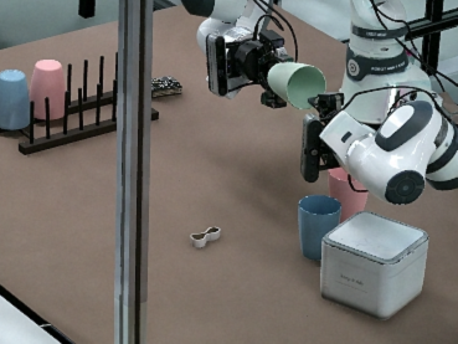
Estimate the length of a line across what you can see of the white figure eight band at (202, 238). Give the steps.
Physical size ≈ 6.1 cm
Opposite edges: (189, 243), (219, 232)
Size in the image = √((219 - 189)² + (243 - 232)²) = 32 px
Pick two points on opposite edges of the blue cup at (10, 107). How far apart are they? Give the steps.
Physical size ≈ 12.1 cm
Opposite edges: (10, 69), (10, 130)
Size in the image = 130 - 69 = 61 px
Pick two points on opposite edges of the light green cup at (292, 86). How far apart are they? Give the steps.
Physical size ≈ 8.2 cm
Opposite edges: (282, 99), (310, 66)
Size in the image = √((310 - 282)² + (99 - 66)²) = 43 px
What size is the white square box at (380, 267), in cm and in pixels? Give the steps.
Physical size ≈ 20.3 cm
Opposite edges: (321, 247), (423, 282)
Size in the image = √((423 - 321)² + (282 - 247)²) = 108 px
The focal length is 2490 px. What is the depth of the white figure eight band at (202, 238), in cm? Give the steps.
Depth = focal length · physical size / size in the image = 2490 · 6.1 / 32 = 474.7 cm
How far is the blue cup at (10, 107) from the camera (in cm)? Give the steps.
Depth = focal length · physical size / size in the image = 2490 · 12.1 / 61 = 493.9 cm
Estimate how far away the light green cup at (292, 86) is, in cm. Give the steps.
Depth = focal length · physical size / size in the image = 2490 · 8.2 / 43 = 474.8 cm
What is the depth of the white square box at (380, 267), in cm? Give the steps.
Depth = focal length · physical size / size in the image = 2490 · 20.3 / 108 = 468.0 cm
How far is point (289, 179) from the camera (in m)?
4.867
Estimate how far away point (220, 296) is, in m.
4.452
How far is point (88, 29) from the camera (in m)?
5.480
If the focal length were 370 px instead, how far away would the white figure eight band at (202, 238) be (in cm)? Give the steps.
Depth = focal length · physical size / size in the image = 370 · 6.1 / 32 = 70.5 cm
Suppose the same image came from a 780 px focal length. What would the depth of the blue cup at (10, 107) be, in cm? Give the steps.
Depth = focal length · physical size / size in the image = 780 · 12.1 / 61 = 154.7 cm
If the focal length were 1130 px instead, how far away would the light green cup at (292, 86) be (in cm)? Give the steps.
Depth = focal length · physical size / size in the image = 1130 · 8.2 / 43 = 215.5 cm
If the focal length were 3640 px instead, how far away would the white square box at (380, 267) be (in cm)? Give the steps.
Depth = focal length · physical size / size in the image = 3640 · 20.3 / 108 = 684.2 cm
